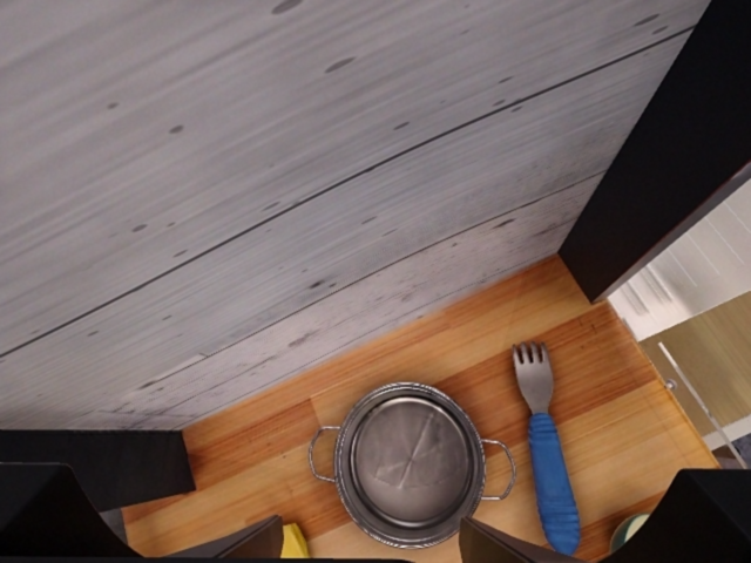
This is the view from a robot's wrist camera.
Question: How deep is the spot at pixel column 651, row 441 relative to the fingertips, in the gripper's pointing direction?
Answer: Approximately 12.8 centimetres.

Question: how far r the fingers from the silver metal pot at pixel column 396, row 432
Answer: About 17.7 centimetres straight-line.

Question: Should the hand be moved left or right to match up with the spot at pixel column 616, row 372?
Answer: I'd say right.

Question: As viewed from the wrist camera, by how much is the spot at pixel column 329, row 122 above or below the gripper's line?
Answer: You need 12.5 centimetres up.

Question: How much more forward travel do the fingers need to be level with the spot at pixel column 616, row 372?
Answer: 15.9 centimetres from the fingertips.

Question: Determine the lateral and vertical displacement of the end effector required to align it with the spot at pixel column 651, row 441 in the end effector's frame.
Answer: The gripper should go 18.6 centimetres right and 7.9 centimetres down.

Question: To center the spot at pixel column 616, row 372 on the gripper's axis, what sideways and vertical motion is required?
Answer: Go 17.2 centimetres right and 4.6 centimetres down.

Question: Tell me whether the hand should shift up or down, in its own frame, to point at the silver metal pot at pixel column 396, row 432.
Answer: Move down.

